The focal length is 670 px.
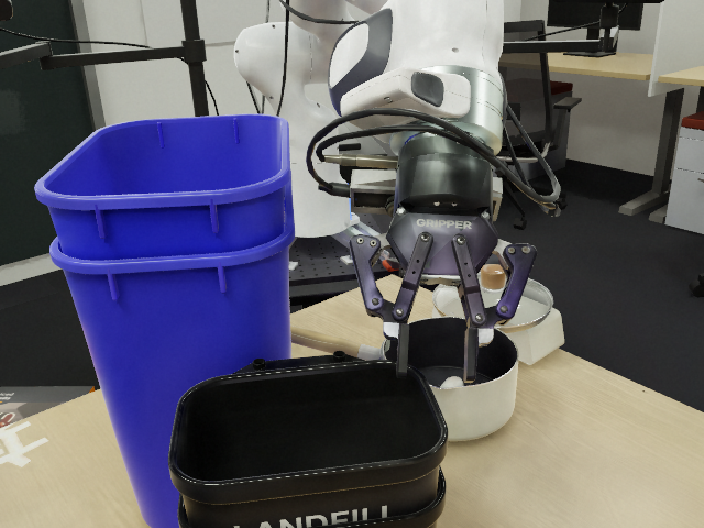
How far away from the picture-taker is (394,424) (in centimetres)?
56.2

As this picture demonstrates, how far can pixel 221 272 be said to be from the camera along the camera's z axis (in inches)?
20.41

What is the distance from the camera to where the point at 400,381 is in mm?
543

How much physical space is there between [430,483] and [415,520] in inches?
1.05

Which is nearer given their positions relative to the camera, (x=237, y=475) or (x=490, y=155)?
(x=490, y=155)

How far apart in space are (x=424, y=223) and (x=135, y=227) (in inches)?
8.58

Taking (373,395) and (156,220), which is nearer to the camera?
(156,220)

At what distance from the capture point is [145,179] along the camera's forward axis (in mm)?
756

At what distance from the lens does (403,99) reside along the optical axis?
1.502 ft

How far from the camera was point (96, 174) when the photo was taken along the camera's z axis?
0.66 metres

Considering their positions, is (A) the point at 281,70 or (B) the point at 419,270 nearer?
(B) the point at 419,270

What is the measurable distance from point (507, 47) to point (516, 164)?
749 mm

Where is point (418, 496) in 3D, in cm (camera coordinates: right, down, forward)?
(4.5, 15.9, 45.4)

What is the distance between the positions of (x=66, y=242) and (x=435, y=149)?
11.59 inches

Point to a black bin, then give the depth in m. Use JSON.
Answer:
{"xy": [358, 433], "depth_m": 0.566}

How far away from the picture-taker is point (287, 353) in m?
0.61

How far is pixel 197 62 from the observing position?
4.197ft

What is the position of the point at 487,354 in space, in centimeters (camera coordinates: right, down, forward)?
(17.9, 11.9, 87.5)
